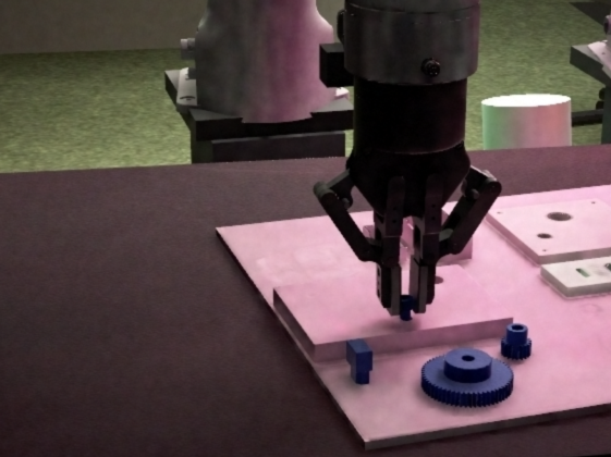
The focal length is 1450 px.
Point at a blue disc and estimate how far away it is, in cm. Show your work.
Position in the image: (457, 386)
Endpoints: (421, 378), (513, 378)
Size in pixels = 513 - 421 = 92 px
True size ≈ 6.0 cm
Distance = focal length · true size / size in pixels = 1450 · 6.0 / 92 = 94.6 cm
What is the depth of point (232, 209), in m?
1.289
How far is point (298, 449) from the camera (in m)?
0.894
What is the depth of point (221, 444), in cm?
90.0
